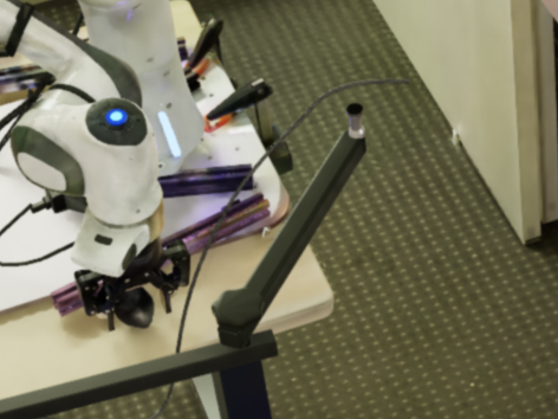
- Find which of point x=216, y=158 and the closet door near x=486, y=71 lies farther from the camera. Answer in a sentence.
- The closet door near x=486, y=71 is farther.
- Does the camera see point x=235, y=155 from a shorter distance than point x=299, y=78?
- Yes
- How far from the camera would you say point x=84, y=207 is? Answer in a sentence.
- The camera is 2.67m from point x=84, y=207.
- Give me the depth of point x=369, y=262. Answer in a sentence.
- I'd say 3.92m.
